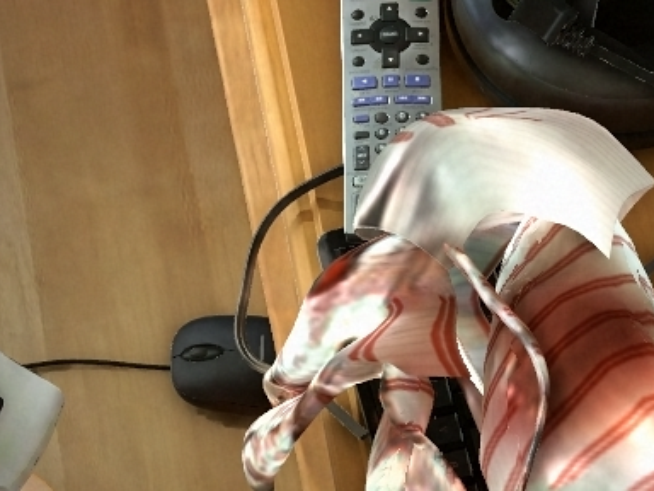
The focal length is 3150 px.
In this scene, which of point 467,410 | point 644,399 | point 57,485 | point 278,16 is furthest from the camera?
point 57,485

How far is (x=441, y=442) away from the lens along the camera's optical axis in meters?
1.51

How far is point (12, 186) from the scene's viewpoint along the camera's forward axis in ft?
6.77

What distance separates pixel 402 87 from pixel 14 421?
269 millimetres

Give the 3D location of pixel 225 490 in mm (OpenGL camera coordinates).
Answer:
(-63, -153, -1971)

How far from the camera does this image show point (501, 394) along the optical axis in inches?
56.43

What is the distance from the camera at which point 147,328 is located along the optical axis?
6.627 feet

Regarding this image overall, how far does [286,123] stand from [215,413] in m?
0.42

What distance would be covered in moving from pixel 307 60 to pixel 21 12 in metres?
0.54

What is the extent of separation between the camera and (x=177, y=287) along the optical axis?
2.03m

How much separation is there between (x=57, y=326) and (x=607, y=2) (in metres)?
0.57

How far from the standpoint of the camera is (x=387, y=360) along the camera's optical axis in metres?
1.44

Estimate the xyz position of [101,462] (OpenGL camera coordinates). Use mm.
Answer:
(-142, -136, -1978)

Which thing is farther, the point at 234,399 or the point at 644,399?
the point at 234,399

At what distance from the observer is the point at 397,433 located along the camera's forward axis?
146.9cm

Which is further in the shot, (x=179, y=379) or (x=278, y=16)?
(x=179, y=379)

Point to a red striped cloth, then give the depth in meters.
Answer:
(581, 352), 1.417 meters

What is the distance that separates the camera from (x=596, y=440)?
55.51 inches
